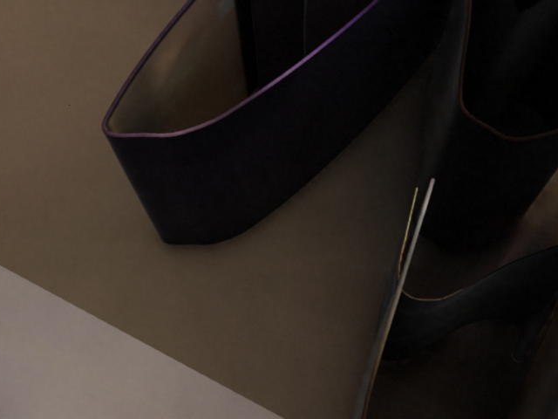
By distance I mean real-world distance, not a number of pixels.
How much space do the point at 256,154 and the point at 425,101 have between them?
0.787 ft

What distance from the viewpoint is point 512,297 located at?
2.015 ft

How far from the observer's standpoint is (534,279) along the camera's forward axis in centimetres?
57.6

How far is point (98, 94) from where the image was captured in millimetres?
775

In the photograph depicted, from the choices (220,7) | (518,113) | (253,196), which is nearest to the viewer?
(220,7)

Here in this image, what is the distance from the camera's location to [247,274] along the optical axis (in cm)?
70.2

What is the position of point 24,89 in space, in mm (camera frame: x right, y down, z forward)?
(-253, -119, 779)

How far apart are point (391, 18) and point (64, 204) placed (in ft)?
1.14

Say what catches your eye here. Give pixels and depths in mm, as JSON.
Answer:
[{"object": "black tote bag", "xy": [516, 298], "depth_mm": 619}]

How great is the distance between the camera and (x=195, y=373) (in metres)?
0.67

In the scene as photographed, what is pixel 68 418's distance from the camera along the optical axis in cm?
66.2

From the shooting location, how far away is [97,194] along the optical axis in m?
0.74

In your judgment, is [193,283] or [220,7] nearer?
[220,7]

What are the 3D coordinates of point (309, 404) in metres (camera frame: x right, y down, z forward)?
(0.026, 0.165, 0.659)

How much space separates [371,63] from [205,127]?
0.18m

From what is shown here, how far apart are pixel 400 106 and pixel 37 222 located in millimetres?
363

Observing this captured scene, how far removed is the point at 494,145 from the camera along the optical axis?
1.670ft
